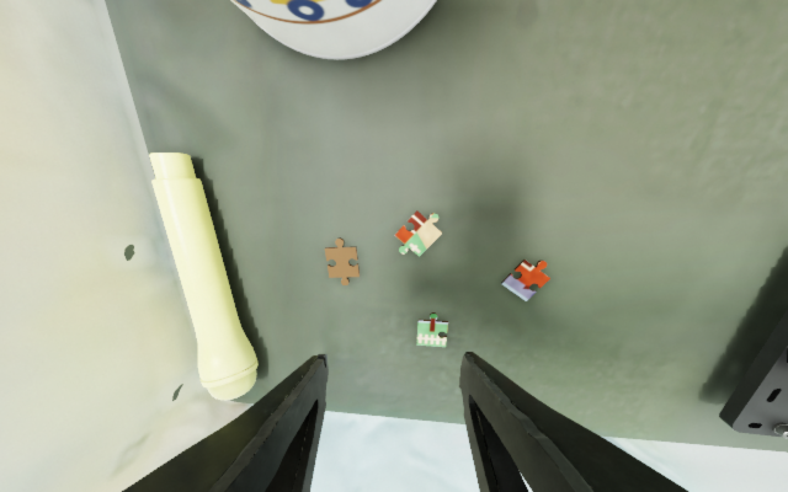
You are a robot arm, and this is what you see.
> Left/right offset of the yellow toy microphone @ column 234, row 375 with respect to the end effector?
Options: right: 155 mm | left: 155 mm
left: 155 mm
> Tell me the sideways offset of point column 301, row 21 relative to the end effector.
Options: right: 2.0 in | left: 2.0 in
left: 2.0 in
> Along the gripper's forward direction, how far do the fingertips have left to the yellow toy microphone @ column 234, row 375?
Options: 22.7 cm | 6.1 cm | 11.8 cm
11.8 cm
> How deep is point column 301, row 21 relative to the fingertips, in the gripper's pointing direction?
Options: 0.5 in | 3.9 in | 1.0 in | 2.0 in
3.9 in
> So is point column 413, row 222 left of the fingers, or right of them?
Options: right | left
right
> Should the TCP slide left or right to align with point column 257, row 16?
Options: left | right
left
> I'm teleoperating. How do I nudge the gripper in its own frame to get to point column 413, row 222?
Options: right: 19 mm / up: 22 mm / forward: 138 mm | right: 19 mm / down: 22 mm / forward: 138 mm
right: 19 mm / up: 22 mm / forward: 138 mm
